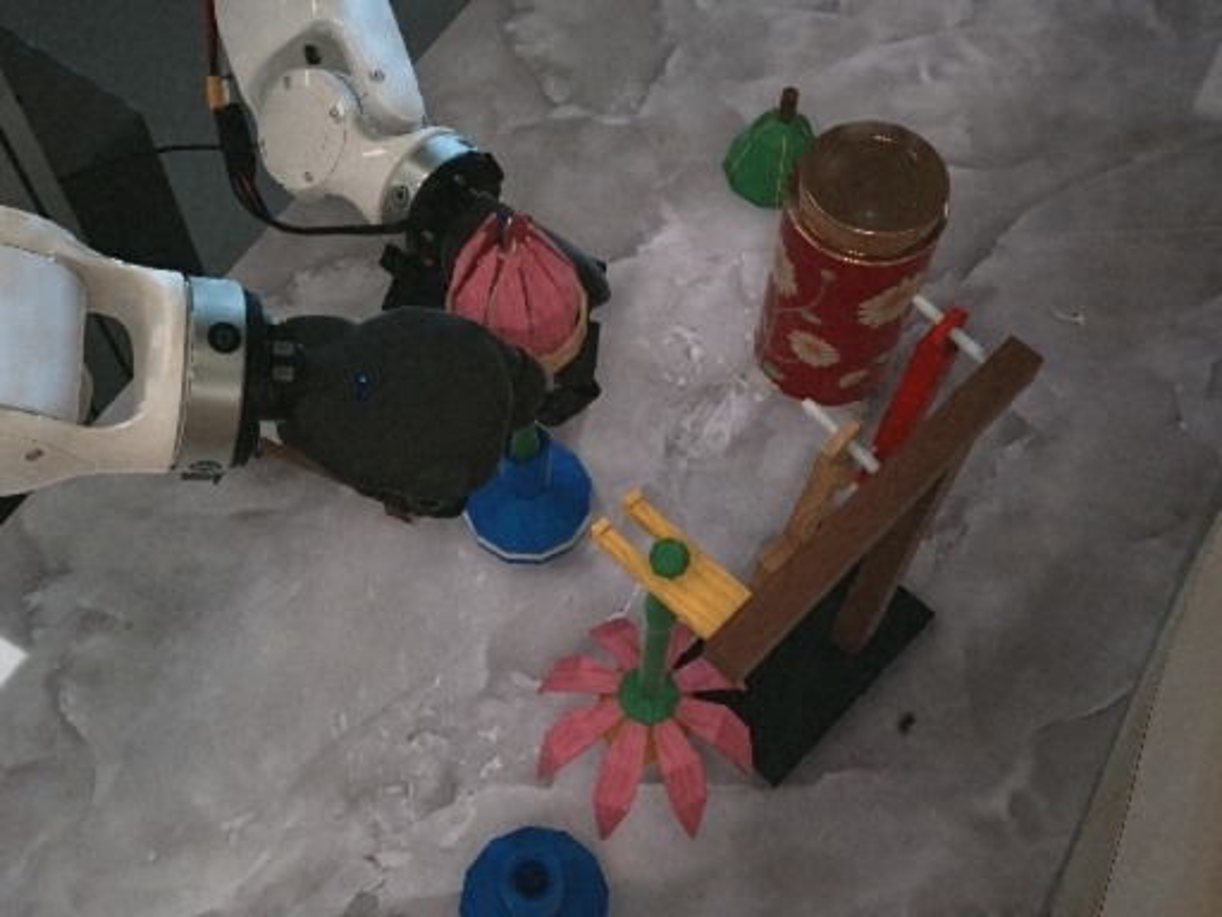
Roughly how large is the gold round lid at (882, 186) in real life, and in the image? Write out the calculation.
True size ≈ 9.1 cm
Opposite edges: (800, 186), (949, 186)
Apparent size = 949 - 800 = 149 px
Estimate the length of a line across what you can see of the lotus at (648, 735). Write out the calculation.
True size ≈ 11.1 cm
Opposite edges: (566, 656), (708, 793)
Apparent size = √((708 - 566)² + (793 - 656)²) = 197 px
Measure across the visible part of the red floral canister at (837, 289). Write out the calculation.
True size ≈ 9.7 cm
Opposite edges: (768, 269), (911, 311)
Apparent size = √((911 - 768)² + (311 - 269)²) = 149 px
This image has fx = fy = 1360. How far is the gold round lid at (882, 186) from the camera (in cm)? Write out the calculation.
Depth = focal length · true size / apparent size = 1360 · 9.1 / 149 = 83.1 cm
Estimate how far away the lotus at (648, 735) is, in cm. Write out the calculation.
Depth = focal length · true size / apparent size = 1360 · 11.1 / 197 = 76.6 cm
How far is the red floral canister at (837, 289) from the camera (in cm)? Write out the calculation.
Depth = focal length · true size / apparent size = 1360 · 9.7 / 149 = 88.5 cm
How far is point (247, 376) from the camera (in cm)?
53.8
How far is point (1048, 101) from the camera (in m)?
1.126
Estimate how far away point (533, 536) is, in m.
0.885
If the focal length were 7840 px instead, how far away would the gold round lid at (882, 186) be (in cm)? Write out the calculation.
Depth = focal length · true size / apparent size = 7840 · 9.1 / 149 = 478.8 cm
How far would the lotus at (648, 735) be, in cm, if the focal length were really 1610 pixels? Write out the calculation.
Depth = focal length · true size / apparent size = 1610 · 11.1 / 197 = 90.7 cm
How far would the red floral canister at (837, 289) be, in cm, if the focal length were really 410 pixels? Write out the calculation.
Depth = focal length · true size / apparent size = 410 · 9.7 / 149 = 26.7 cm
